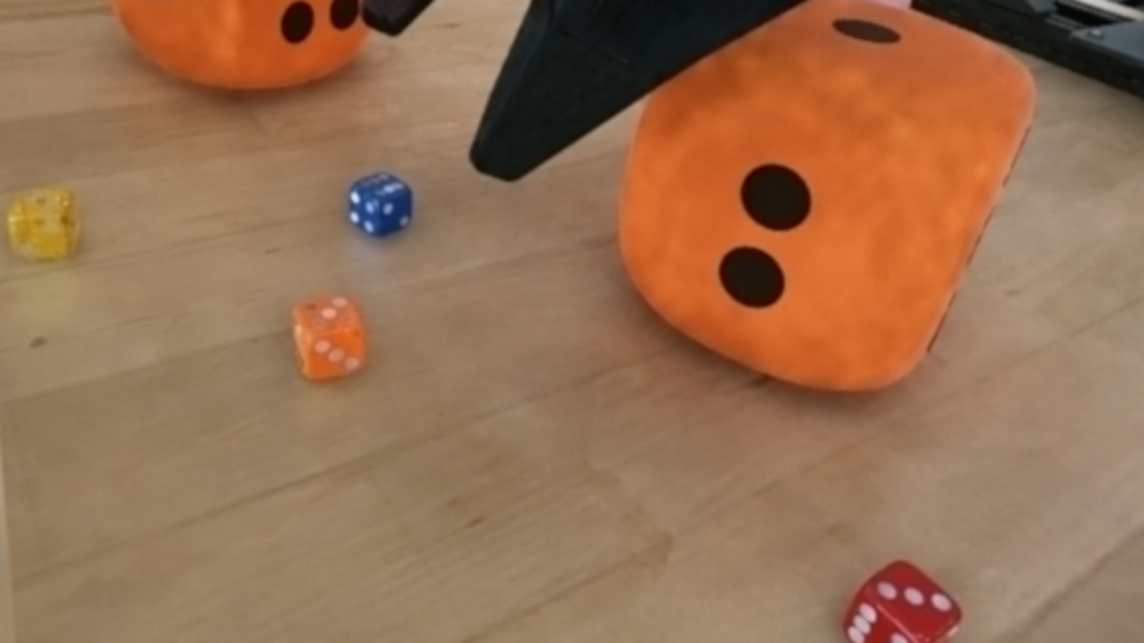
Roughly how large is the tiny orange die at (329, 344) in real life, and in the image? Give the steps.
True size ~ 1.8 cm
Opposite edges: (329, 296), (329, 375)
Size in the image = 375 - 296 = 79 px
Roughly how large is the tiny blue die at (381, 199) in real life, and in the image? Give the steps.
True size ~ 2.0 cm
Opposite edges: (381, 172), (381, 237)
Size in the image = 237 - 172 = 65 px
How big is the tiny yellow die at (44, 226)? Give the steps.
True size ~ 1.8 cm
Opposite edges: (44, 190), (44, 258)
Size in the image = 258 - 190 = 68 px
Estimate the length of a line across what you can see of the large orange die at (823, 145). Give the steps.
True size ~ 9.9 cm
Opposite edges: (729, 356), (887, 6)
Size in the image = sqrt((887 - 729)**2 + (356 - 6)**2) = 384 px
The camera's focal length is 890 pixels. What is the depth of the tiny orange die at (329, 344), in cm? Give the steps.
Distance from the camera = focal length * true size / size in the image = 890 * 1.8 / 79 = 20.3 cm
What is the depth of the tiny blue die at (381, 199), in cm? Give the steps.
Distance from the camera = focal length * true size / size in the image = 890 * 2.0 / 65 = 27.4 cm
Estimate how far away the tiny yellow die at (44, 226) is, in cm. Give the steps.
Distance from the camera = focal length * true size / size in the image = 890 * 1.8 / 68 = 23.6 cm
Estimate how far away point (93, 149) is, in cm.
28.6
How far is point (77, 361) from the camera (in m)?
0.203
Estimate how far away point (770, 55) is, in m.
0.197
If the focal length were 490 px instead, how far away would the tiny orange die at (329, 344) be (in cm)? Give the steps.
Distance from the camera = focal length * true size / size in the image = 490 * 1.8 / 79 = 11.2 cm
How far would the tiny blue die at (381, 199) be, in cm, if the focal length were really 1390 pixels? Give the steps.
Distance from the camera = focal length * true size / size in the image = 1390 * 2.0 / 65 = 42.8 cm
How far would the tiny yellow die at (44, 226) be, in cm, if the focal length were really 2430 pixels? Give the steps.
Distance from the camera = focal length * true size / size in the image = 2430 * 1.8 / 68 = 64.3 cm
